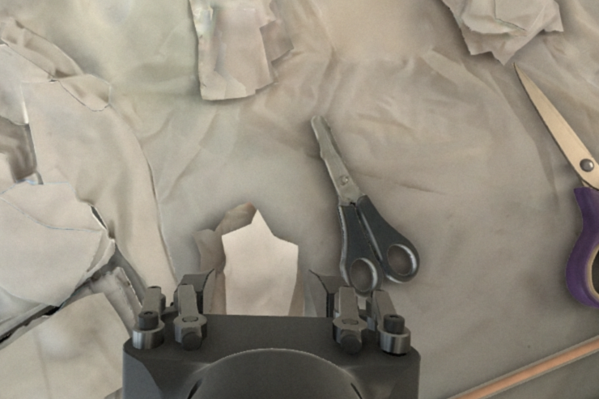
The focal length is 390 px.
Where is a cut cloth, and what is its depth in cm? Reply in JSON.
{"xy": [221, 68], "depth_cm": 28.6}
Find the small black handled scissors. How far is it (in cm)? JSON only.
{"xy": [332, 155], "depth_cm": 28.0}
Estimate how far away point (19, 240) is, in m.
0.220
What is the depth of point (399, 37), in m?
0.301
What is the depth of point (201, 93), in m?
0.288
